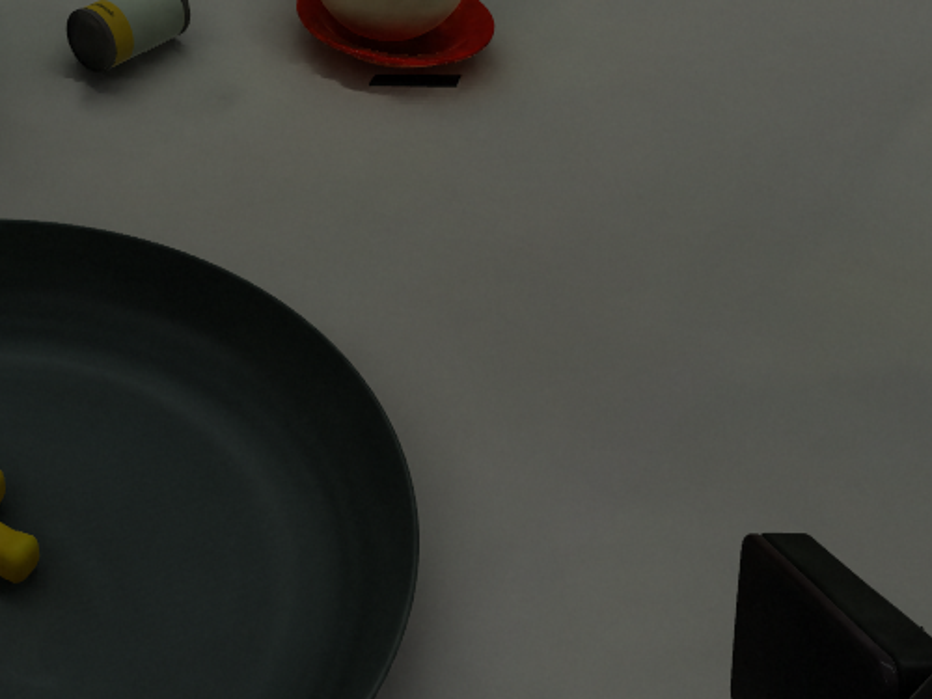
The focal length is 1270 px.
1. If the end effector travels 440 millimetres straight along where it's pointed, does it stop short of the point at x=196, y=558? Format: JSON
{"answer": false}
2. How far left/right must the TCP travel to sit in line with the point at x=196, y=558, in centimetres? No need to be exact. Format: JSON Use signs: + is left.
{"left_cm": 4}
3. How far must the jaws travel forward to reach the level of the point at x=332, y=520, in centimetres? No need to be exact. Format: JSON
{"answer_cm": 22}
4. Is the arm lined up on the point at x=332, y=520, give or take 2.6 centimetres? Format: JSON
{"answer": false}
